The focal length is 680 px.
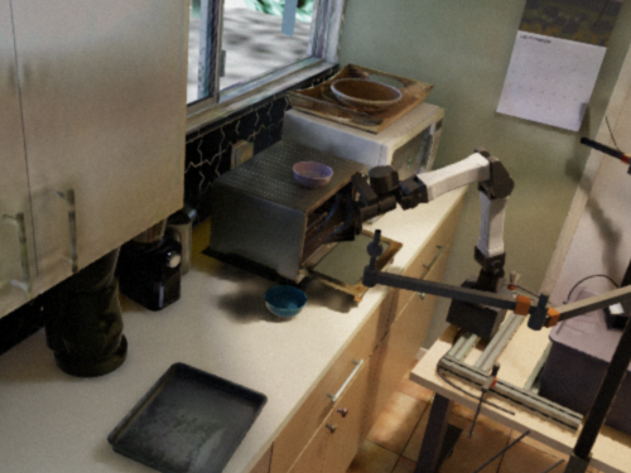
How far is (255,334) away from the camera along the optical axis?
5.681ft

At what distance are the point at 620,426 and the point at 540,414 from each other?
209 mm

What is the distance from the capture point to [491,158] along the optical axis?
1771mm

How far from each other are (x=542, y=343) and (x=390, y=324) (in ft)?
1.559

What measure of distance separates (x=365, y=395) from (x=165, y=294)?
0.855 metres

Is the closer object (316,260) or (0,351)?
(0,351)

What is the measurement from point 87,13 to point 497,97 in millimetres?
1936

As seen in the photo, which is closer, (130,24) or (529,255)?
(130,24)

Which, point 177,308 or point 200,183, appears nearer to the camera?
point 177,308

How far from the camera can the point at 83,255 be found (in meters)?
1.117

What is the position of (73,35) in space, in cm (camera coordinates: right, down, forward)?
(-33.9, -28.1, 94.5)

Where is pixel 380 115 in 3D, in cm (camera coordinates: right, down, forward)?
(22.6, -42.3, 238.7)

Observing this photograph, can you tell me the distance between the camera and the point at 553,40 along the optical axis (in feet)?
7.935

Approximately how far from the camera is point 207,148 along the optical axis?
208.6 cm

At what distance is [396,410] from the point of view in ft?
9.495

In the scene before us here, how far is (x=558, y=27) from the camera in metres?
2.395

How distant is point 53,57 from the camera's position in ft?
3.028
